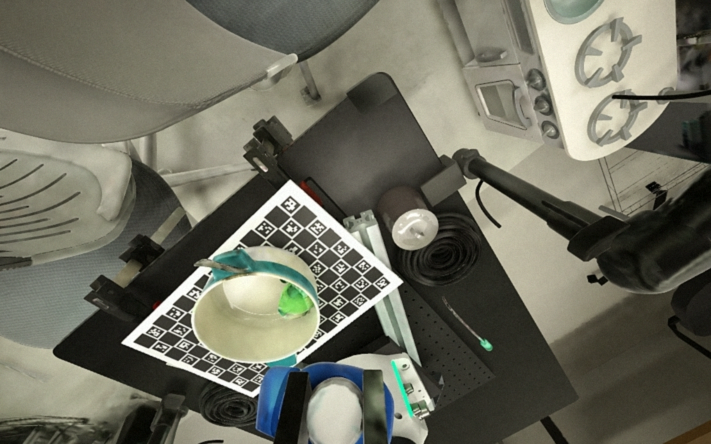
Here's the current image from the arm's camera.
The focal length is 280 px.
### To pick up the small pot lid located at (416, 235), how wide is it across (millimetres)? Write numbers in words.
Fifty-five millimetres

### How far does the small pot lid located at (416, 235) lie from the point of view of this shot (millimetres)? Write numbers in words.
Three hundred seven millimetres

